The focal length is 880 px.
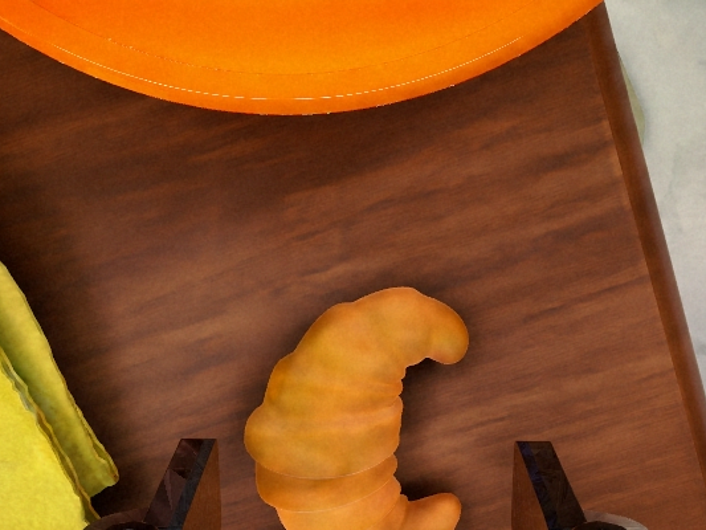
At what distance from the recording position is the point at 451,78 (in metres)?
0.14

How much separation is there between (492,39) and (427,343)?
6.8 cm

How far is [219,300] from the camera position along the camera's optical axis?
0.20m

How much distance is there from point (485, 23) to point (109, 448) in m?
0.13

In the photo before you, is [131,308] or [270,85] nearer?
[270,85]

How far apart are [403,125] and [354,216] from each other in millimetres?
22

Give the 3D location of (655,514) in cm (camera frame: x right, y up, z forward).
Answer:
(7.2, -6.0, 20.9)

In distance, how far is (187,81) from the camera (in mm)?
141

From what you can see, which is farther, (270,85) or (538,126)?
(538,126)

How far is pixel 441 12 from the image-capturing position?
15.9 cm

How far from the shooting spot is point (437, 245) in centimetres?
19.2

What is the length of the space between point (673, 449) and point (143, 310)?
12.6 cm

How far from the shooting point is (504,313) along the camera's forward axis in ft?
0.64

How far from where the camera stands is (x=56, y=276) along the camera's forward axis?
0.19 metres

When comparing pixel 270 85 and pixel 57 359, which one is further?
pixel 57 359

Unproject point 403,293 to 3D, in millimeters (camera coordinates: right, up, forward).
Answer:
(11, -6, 185)

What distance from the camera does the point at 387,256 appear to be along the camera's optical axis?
193 millimetres
